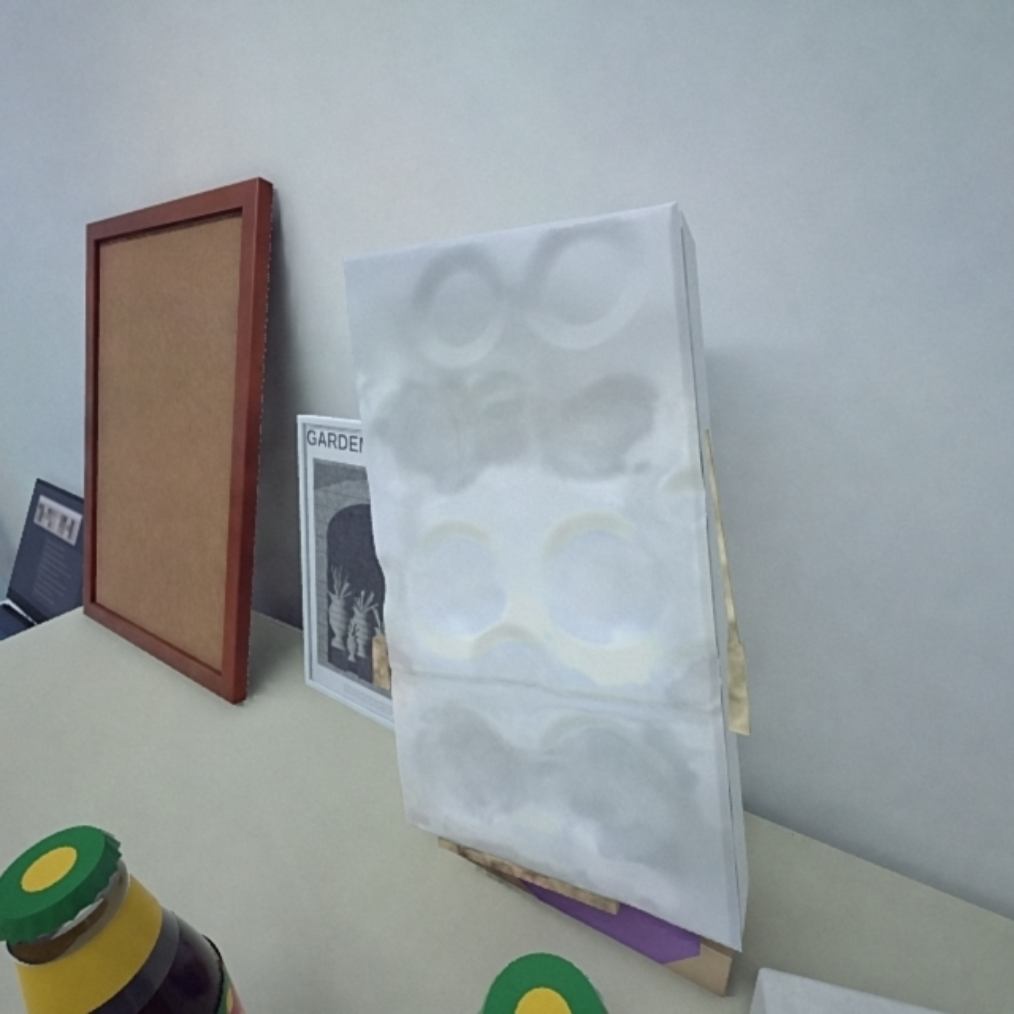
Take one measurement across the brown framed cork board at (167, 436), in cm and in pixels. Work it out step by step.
Real size ≈ 41.9 cm
Opposite edges: (156, 659), (180, 198)
Size in pixels = sqrt((180 - 156)^2 + (659 - 198)^2) = 462 px
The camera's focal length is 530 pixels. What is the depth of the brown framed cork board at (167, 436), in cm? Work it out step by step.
Depth = focal length * real size / size in pixels = 530 * 41.9 / 462 = 48.1 cm
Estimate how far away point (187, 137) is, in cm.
43.9
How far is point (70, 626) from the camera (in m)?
0.585
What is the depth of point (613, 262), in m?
0.215
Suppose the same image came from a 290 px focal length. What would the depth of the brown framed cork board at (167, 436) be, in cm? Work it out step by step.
Depth = focal length * real size / size in pixels = 290 * 41.9 / 462 = 26.3 cm
